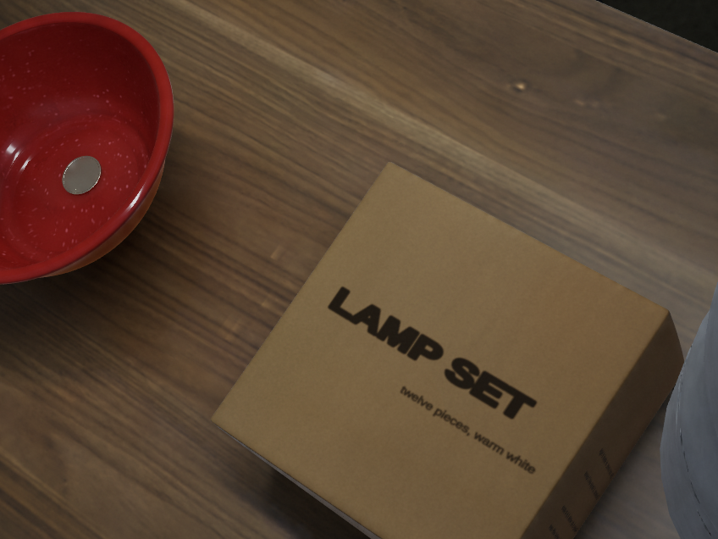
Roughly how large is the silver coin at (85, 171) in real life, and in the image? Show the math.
True span: about 2.4 cm
Edges: (66, 190), (97, 160)
Span in pixels = sqrt((97 - 66)^2 + (190 - 160)^2) = 43 px
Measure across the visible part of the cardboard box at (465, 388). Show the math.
True span: about 16.8 cm
Edges: (305, 281), (609, 484)
Span in pixels = sqrt((609 - 305)^2 + (484 - 281)^2) = 366 px
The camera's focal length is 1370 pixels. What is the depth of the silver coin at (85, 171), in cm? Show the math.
Distance from the camera = focal length * true span / span in pixels = 1370 * 2.4 / 43 = 76.5 cm
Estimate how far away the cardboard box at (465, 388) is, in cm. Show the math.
Distance from the camera = focal length * true span / span in pixels = 1370 * 16.8 / 366 = 62.9 cm
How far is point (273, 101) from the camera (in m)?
0.80
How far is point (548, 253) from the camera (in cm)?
61.1
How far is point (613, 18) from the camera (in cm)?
74.6
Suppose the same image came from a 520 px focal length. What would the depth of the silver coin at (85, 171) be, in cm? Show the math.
Distance from the camera = focal length * true span / span in pixels = 520 * 2.4 / 43 = 29.0 cm
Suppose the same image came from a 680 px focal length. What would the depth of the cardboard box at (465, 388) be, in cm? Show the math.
Distance from the camera = focal length * true span / span in pixels = 680 * 16.8 / 366 = 31.2 cm
